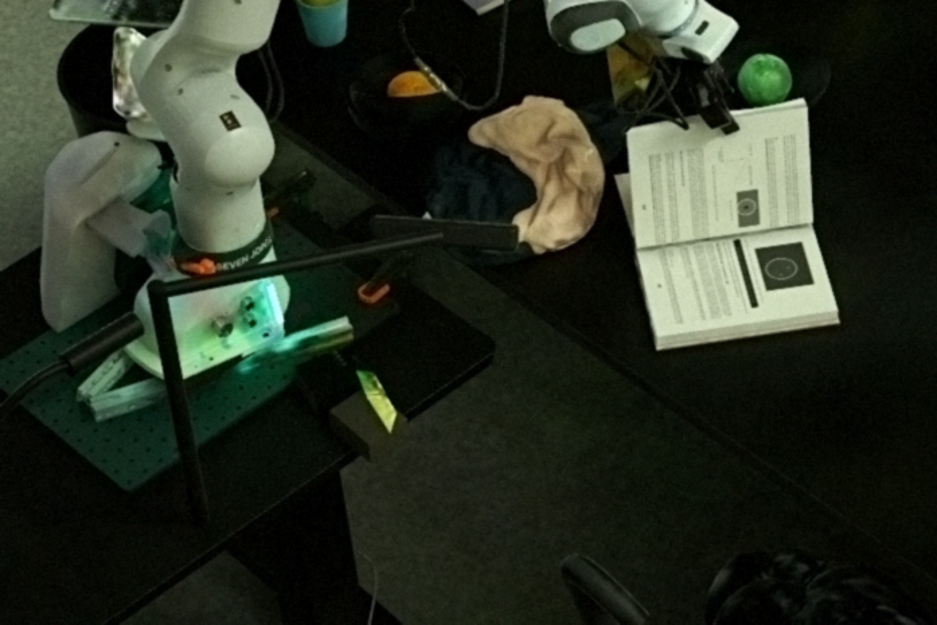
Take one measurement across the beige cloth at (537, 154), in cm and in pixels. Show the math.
Physical size ≈ 21.0 cm
Opposite edges: (514, 106), (579, 239)
Apparent size = √((579 - 514)² + (239 - 106)²) = 148 px
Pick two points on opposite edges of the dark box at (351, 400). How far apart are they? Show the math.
Physical size ≈ 7.8 cm
Opposite edges: (329, 417), (379, 381)
Apparent size = √((379 - 329)² + (417 - 381)²) = 62 px
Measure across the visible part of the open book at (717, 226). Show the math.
Physical size ≈ 24.2 cm
Opposite edges: (631, 239), (813, 212)
Apparent size = √((813 - 631)² + (239 - 212)²) = 184 px
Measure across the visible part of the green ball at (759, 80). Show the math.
Physical size ≈ 7.2 cm
Opposite edges: (739, 86), (790, 73)
Apparent size = √((790 - 739)² + (86 - 73)²) = 53 px
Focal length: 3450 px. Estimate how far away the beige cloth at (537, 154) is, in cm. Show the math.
Distance = focal length × physical size / apparent size = 3450 × 21.0 / 148 = 489.5 cm
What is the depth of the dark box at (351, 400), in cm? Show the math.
Distance = focal length × physical size / apparent size = 3450 × 7.8 / 62 = 434.0 cm
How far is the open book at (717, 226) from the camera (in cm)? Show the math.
Distance = focal length × physical size / apparent size = 3450 × 24.2 / 184 = 453.8 cm
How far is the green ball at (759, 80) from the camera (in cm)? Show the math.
Distance = focal length × physical size / apparent size = 3450 × 7.2 / 53 = 468.7 cm
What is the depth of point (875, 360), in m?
4.419
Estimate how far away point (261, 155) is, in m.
4.142
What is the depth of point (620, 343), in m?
4.474
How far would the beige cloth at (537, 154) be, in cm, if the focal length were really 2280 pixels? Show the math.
Distance = focal length × physical size / apparent size = 2280 × 21.0 / 148 = 323.5 cm
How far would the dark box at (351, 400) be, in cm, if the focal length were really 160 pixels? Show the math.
Distance = focal length × physical size / apparent size = 160 × 7.8 / 62 = 20.1 cm
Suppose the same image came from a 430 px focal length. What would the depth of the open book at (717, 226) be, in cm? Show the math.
Distance = focal length × physical size / apparent size = 430 × 24.2 / 184 = 56.6 cm
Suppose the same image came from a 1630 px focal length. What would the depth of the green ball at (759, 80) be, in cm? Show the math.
Distance = focal length × physical size / apparent size = 1630 × 7.2 / 53 = 221.4 cm
